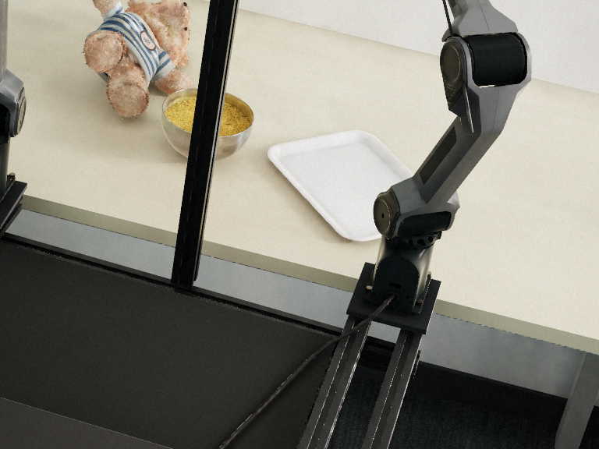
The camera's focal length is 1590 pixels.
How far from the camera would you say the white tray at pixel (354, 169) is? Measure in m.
Estimated at 2.46m.
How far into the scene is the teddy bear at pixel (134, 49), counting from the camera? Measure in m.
The depth is 2.48m.
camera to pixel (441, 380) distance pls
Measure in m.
About 3.19m.
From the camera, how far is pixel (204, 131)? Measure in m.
2.03m, roughly.
